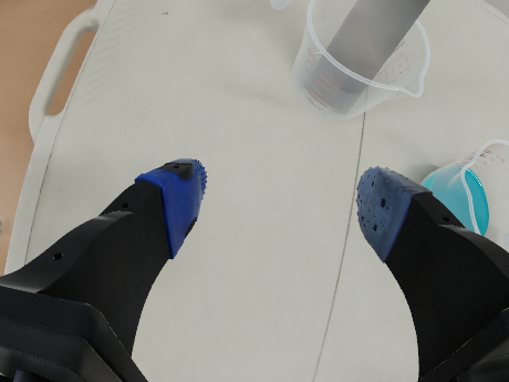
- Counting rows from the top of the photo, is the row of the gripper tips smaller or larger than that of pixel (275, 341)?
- The row number is smaller for the gripper tips.
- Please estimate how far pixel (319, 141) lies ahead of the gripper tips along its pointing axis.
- Along where the gripper points, the separation between its tips and pixel (319, 141) is 5.3 inches.
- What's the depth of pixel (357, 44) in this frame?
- Looking through the camera, pixel (357, 44) is about 9.1 inches away.
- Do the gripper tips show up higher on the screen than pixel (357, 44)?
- No.
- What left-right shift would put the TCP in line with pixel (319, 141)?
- To be in line with pixel (319, 141), the fingertips should slide 1.6 inches to the right.
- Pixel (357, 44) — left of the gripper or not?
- no
